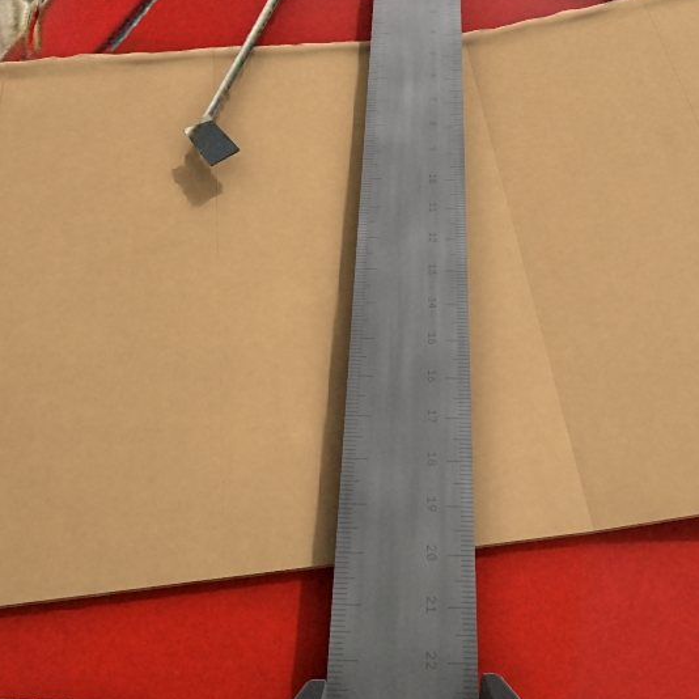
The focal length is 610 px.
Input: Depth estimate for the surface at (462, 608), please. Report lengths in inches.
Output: 4.3 inches
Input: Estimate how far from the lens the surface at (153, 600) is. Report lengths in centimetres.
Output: 12.7 centimetres
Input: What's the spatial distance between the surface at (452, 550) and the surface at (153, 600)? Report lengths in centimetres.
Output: 6.4 centimetres
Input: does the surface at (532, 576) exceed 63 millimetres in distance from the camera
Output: Yes
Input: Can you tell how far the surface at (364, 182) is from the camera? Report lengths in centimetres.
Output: 17.0 centimetres
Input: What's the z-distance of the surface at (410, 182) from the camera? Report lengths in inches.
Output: 6.7 inches
